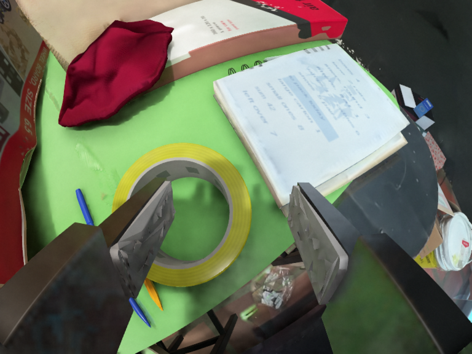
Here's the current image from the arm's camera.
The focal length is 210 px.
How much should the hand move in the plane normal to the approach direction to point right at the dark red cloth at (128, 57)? left: 107 mm; up: 91 mm
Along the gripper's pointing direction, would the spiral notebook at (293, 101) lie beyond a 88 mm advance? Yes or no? yes
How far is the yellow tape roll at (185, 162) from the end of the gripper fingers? approx. 97 mm
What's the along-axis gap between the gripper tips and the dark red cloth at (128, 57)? approx. 133 mm
